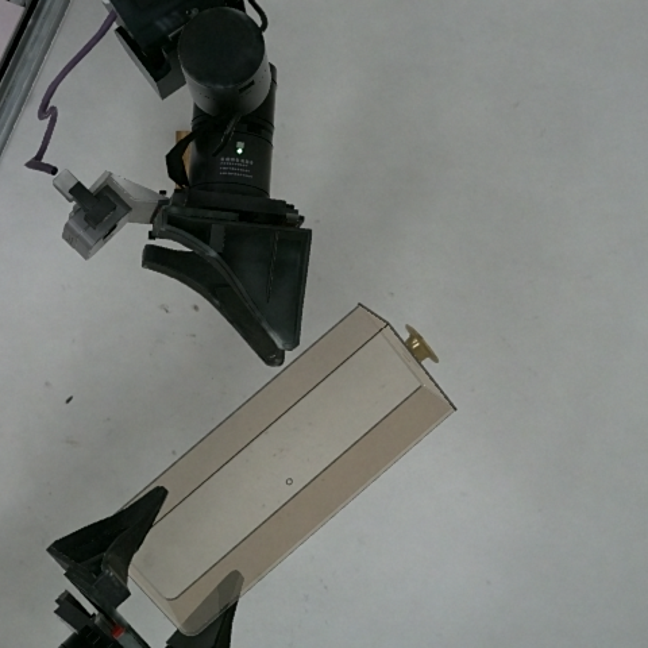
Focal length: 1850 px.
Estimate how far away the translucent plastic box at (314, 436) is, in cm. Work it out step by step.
Actual size ≈ 23.6 cm
Edge pixels: (140, 587), (425, 340)
Size in the image = √((425 − 140)² + (587 − 340)²) = 377 px
Distance = focal length × actual size ÷ size in the image = 1850 × 23.6 ÷ 377 = 115.8 cm
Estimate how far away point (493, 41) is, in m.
1.664
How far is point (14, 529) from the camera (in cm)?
158.1
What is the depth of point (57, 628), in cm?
157.1
